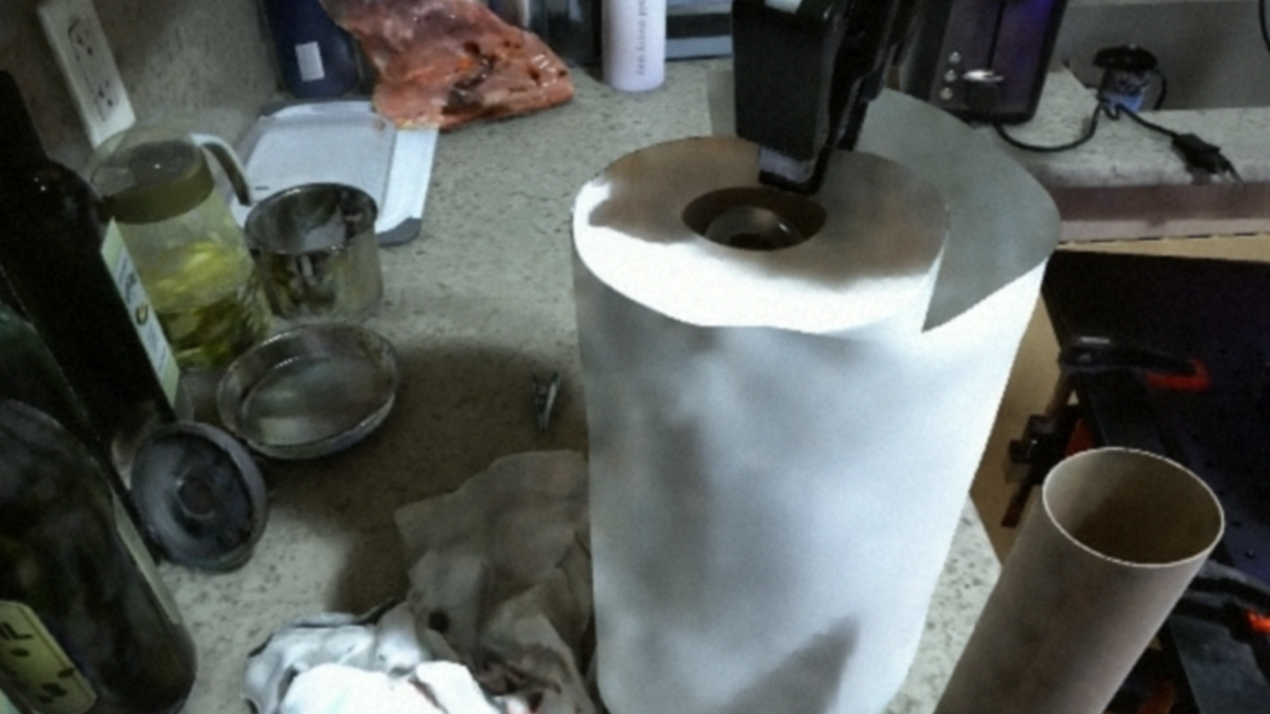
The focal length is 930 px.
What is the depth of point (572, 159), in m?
0.974
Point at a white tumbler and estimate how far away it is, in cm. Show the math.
Position in the image: (642, 25)
Endpoints: (602, 16), (665, 16)
Apparent span = 665 − 602 = 63 px
Physical span ≈ 7.0 cm
Distance from the camera = focal length × physical span / apparent span = 930 × 7.0 / 63 = 103.3 cm
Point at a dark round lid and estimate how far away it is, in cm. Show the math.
Position in the image: (221, 479)
Endpoints: (138, 449), (260, 539)
Apparent span = √((260 − 138)² + (539 − 449)²) = 152 px
Physical span ≈ 9.7 cm
Distance from the camera = focal length × physical span / apparent span = 930 × 9.7 / 152 = 59.3 cm
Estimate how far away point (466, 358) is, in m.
0.740
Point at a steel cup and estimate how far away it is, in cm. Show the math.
Position in the image: (347, 280)
Endpoints: (262, 257), (379, 249)
Apparent span = √((379 − 262)² + (257 − 249)²) = 117 px
Physical span ≈ 9.1 cm
Distance from the camera = focal length × physical span / apparent span = 930 × 9.1 / 117 = 72.3 cm
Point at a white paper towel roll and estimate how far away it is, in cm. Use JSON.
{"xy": [832, 459], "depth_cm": 30.0}
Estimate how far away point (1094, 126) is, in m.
0.980
